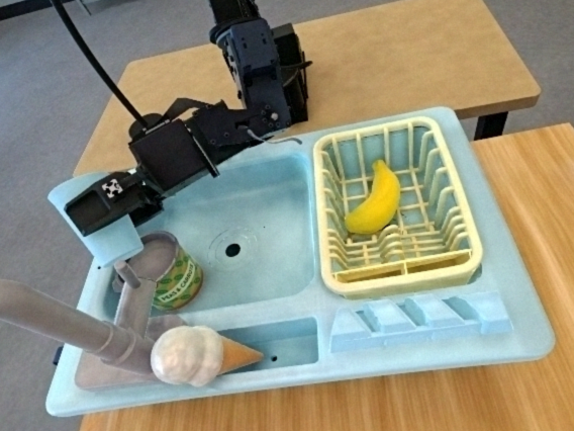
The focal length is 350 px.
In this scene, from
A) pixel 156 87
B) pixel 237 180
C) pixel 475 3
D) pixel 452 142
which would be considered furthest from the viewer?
pixel 156 87

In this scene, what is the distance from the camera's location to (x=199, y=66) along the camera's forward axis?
0.80m

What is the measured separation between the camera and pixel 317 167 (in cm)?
35.8

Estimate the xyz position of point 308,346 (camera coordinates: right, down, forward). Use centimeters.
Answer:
(1.9, 11.4, 30.1)

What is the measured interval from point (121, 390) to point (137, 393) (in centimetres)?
1.5

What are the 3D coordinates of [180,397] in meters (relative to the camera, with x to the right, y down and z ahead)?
(-0.081, 0.138, 0.272)

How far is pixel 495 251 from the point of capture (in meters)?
0.27

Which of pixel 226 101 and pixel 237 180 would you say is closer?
pixel 237 180

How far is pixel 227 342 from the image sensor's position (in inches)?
10.69

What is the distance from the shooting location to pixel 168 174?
0.979 ft

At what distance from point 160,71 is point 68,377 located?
0.71 metres

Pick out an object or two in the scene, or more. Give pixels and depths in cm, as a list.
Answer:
- yellow banana (385,209): 33.7 cm
- ice cream cone (202,349): 24.7 cm
- yellow dish rack (455,273): 25.5 cm

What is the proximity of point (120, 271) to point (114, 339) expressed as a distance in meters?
0.04

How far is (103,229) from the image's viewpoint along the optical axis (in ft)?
0.94

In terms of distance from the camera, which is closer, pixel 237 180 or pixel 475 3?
pixel 237 180

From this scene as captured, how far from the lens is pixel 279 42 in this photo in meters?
0.51

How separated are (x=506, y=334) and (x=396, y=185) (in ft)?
0.57

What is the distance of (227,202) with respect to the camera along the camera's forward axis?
453mm
